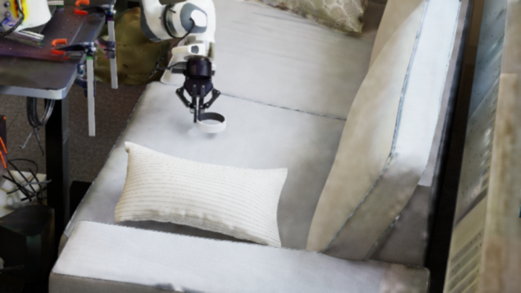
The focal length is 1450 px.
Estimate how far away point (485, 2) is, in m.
4.450
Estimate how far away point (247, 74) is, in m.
4.448
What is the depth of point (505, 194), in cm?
329.2
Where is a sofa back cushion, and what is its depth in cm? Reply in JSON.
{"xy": [399, 115], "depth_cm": 348.4}
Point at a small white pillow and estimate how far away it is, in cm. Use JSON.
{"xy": [181, 194], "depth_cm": 362.5}
